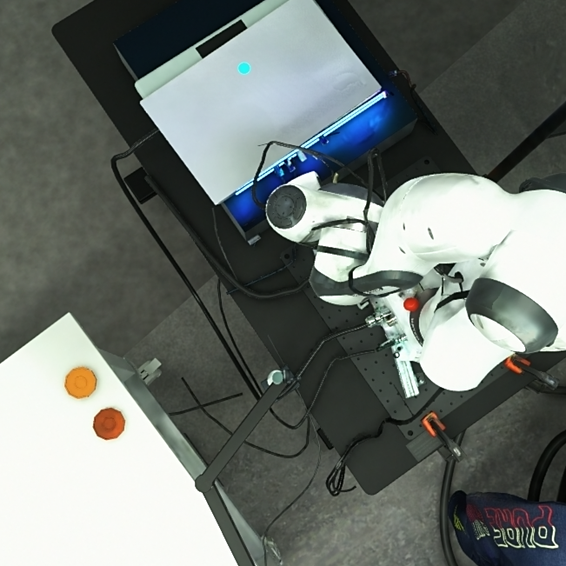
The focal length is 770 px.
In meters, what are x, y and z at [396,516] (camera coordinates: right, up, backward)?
(0.328, -0.679, -2.225)

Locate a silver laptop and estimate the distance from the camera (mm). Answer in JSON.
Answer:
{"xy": [243, 82], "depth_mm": 1501}

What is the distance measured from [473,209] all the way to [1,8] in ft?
6.961

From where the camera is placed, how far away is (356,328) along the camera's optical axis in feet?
4.874

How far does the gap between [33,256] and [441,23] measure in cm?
147.5

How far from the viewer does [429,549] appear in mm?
2211

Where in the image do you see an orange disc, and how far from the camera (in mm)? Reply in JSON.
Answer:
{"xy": [110, 417], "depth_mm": 1516}

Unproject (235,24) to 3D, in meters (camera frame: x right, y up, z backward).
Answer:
(-0.095, 0.515, -1.537)

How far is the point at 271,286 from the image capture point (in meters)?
1.580

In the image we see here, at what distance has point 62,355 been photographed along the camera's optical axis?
154.8 centimetres

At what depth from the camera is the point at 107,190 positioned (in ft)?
7.804

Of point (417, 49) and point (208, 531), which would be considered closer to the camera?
point (208, 531)

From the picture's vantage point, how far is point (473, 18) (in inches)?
96.85

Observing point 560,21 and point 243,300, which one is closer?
point 243,300

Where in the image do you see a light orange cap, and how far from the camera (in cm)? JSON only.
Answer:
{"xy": [83, 389], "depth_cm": 152.7}

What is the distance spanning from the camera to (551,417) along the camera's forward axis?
7.434 ft

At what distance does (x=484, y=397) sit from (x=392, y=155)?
537 millimetres

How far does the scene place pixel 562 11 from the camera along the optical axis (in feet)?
8.079

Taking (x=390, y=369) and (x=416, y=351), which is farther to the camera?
(x=390, y=369)

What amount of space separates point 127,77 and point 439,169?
69.2 cm
